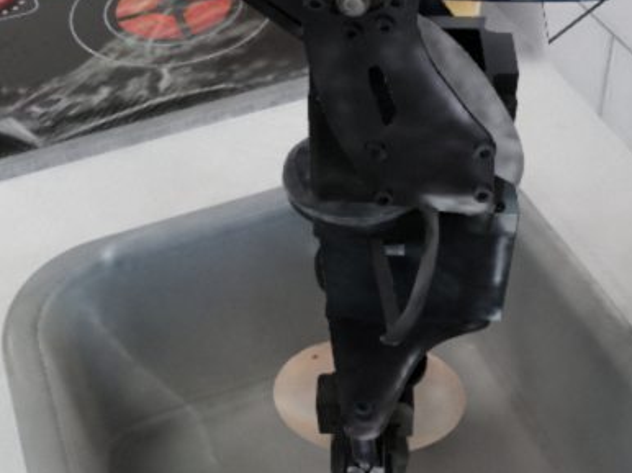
For this photo, is the point at [383, 229] or the point at [532, 64] closer to the camera?
Answer:
Between the point at [383, 229] and the point at [532, 64], the lens is nearest to the point at [383, 229].
Is the point at [207, 274] out past 20 cm from the camera?
Answer:
yes
Depth reading at the point at [261, 27]?
Answer:
As far as I can tell, the point at [261, 27] is 46.3 cm from the camera.
